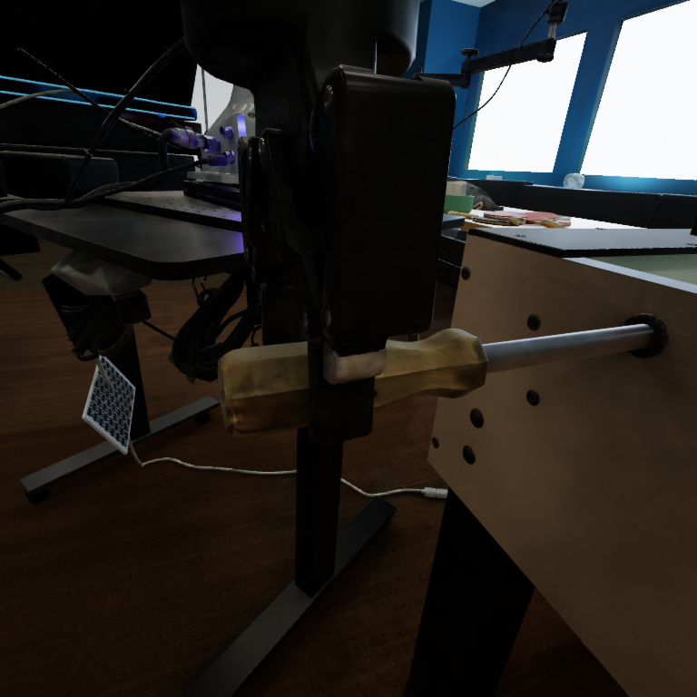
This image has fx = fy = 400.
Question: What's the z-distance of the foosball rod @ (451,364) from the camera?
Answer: 7.5 inches or so.

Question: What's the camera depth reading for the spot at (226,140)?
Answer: It's about 22.4 inches away.

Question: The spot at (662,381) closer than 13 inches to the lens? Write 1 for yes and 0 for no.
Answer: 1

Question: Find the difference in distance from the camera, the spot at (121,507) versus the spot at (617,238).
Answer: Depth difference is 28.4 inches.

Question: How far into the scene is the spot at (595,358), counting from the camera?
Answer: That's 11.7 inches.

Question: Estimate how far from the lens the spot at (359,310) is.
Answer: Around 3.7 inches.

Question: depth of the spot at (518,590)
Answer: The spot at (518,590) sits about 20.7 inches away.

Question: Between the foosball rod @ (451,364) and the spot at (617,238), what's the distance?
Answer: The distance is about 12.7 inches.

